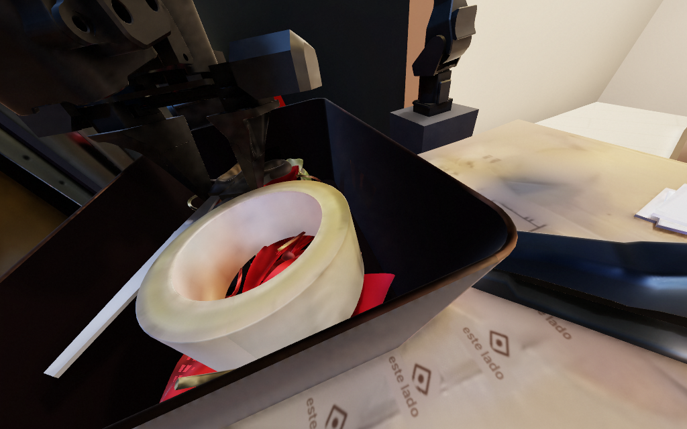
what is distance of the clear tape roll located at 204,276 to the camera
About 0.117 m
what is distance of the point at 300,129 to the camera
About 0.265 m
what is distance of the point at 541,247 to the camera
About 0.126 m
